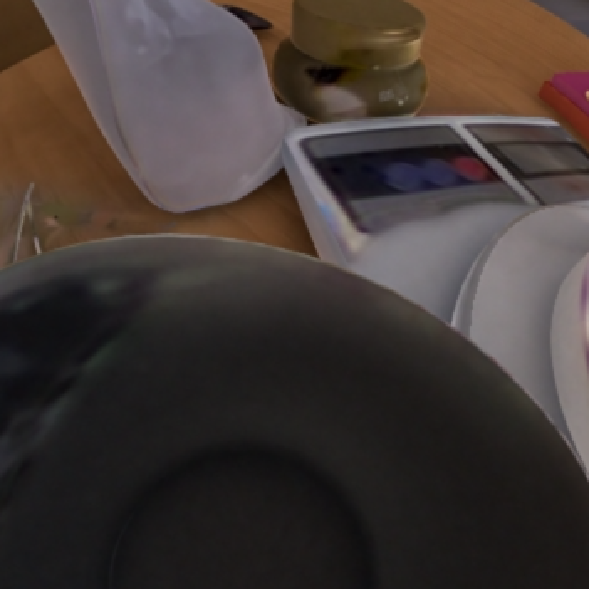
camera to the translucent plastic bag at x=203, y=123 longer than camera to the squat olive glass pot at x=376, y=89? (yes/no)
No

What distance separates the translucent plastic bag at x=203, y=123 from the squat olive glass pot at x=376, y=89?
Roughly 7.7 centimeters.

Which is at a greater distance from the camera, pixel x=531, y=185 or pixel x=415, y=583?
Pixel x=531, y=185 is further.

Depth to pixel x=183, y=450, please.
I'd say 9.6 centimeters.

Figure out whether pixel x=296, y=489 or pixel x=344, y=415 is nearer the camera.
Pixel x=344, y=415 is closest.

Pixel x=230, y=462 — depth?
Its depth is about 10.6 centimeters.

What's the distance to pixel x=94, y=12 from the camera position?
It's roughly 7.0 centimeters from the lens.

